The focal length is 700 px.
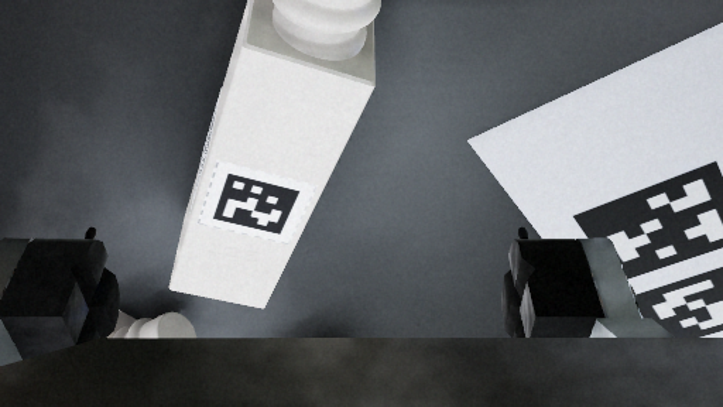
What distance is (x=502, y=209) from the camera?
0.791 ft

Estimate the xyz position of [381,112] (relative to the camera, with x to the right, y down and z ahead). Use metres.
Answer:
(0.006, -0.027, 0.208)

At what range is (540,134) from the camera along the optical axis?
214 mm

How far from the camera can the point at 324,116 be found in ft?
0.549

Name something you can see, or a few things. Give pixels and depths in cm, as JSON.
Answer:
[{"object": "white rectangular block", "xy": [267, 194], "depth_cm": 18.7}]

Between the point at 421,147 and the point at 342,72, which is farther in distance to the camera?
the point at 421,147

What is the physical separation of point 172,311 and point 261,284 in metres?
0.086

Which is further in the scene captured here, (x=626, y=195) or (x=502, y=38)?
(x=626, y=195)

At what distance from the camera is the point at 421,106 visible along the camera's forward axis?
0.207 m

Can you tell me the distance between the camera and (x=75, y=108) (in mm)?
207

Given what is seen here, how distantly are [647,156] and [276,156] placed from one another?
0.396ft

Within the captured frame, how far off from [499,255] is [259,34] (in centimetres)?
14.0

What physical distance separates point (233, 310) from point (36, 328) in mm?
194

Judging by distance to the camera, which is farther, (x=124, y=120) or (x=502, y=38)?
(x=124, y=120)

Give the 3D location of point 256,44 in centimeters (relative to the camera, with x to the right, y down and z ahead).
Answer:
(-2.3, -3.5, 15.4)

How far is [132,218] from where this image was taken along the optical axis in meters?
0.245

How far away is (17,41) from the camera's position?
0.189 meters

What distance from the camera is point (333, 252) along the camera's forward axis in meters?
0.259
